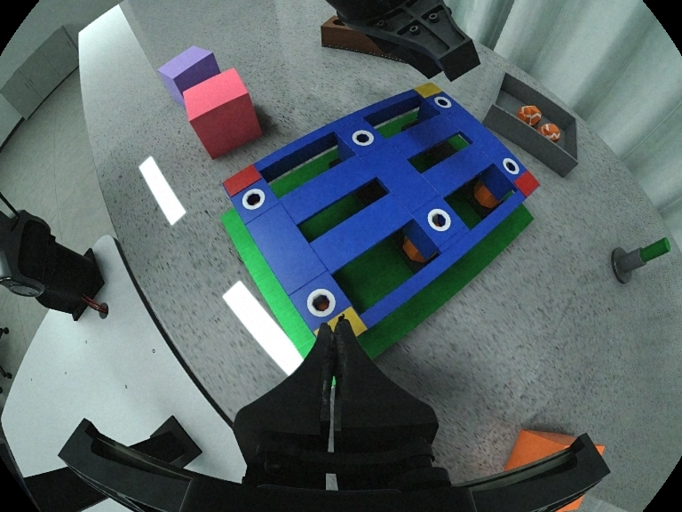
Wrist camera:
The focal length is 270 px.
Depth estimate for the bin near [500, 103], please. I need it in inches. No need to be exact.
11 in
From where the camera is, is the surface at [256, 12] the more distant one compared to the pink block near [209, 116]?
Yes
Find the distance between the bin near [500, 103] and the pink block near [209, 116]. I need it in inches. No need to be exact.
14 in
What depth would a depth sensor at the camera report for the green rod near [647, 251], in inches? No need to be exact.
6 in
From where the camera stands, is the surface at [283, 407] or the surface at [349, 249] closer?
The surface at [283, 407]
